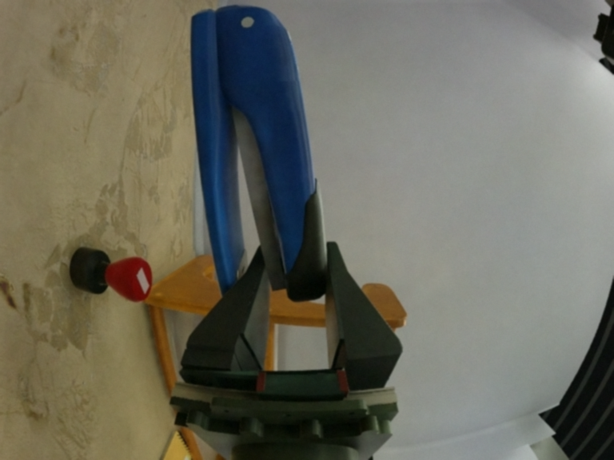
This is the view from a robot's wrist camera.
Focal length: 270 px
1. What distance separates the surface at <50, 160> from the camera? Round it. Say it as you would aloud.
Thirteen centimetres.
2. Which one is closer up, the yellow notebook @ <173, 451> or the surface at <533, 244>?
The yellow notebook @ <173, 451>.
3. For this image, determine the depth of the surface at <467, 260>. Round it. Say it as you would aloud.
Forty-five centimetres.
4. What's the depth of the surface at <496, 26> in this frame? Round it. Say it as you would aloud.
Thirty-six centimetres.
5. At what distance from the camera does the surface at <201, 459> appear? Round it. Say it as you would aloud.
Thirty-four centimetres.
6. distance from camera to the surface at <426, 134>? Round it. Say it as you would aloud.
Forty-one centimetres.
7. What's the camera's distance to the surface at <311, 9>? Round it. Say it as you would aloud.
Thirty-eight centimetres.
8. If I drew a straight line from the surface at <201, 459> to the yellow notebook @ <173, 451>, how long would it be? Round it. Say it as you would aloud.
Eleven centimetres.
